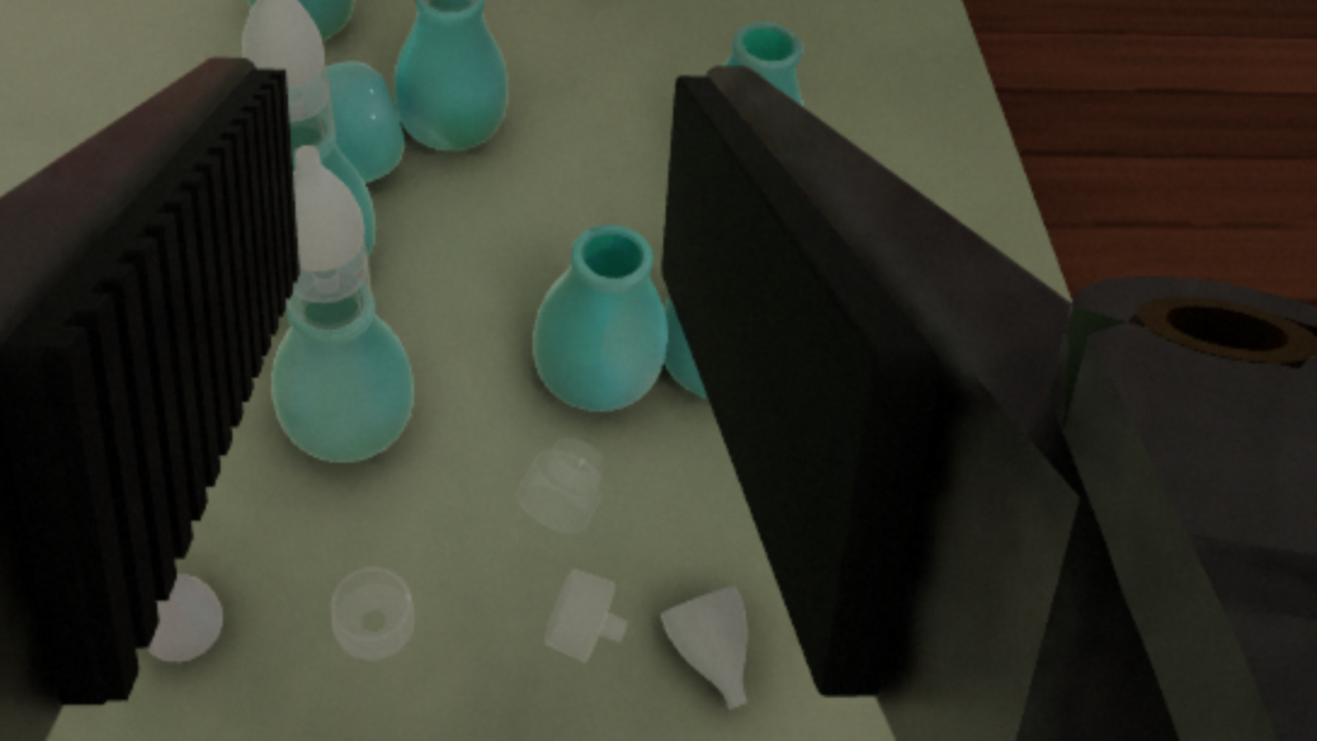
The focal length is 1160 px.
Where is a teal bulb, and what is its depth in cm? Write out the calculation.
Location: (446, 110)
Opposite edges: (395, 71), (505, 71)
Size in pixels = 505 - 395 = 110 px
True size ≈ 3.4 cm
Distance = focal length · true size / size in pixels = 1160 · 3.4 / 110 = 35.9 cm
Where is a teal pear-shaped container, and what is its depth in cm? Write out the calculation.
Location: (623, 330)
Opposite edges: (600, 225), (600, 411)
Size in pixels = 411 - 225 = 186 px
True size ≈ 5.2 cm
Distance = focal length · true size / size in pixels = 1160 · 5.2 / 186 = 32.4 cm
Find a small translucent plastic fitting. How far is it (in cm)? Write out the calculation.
Location: (587, 601)
Opposite edges: (574, 658), (605, 578)
Size in pixels = √((605 - 574)² + (658 - 578)²) = 86 px
True size ≈ 2.0 cm
Distance = focal length · true size / size in pixels = 1160 · 2.0 / 86 = 27.0 cm
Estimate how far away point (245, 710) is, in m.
0.271
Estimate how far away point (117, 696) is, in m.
0.060
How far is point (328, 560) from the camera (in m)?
0.294
